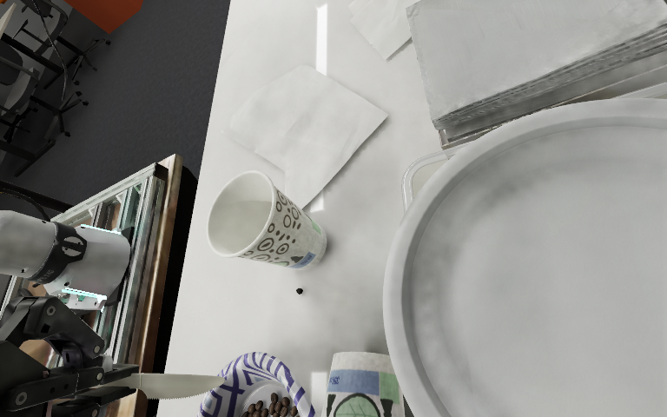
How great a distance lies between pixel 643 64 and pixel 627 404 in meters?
0.19

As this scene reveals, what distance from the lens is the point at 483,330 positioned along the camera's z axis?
0.21 meters

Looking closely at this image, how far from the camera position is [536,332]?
0.20 meters

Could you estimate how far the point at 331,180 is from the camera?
0.46 metres

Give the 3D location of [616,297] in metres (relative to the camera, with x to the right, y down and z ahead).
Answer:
(0.147, 0.046, 0.190)

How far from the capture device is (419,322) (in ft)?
0.73

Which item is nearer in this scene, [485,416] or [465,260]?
[485,416]

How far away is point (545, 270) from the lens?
0.688 feet

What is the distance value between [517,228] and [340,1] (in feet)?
1.71

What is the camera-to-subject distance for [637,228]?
0.644 feet

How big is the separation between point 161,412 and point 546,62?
0.55 metres

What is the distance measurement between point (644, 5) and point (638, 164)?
0.09 m

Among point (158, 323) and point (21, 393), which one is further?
point (158, 323)

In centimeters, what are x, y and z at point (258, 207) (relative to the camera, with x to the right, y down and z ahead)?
(-8.4, -0.1, 41.1)

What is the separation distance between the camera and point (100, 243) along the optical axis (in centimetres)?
75.3

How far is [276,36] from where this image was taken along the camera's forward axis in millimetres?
659

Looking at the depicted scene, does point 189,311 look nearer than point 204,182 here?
Yes
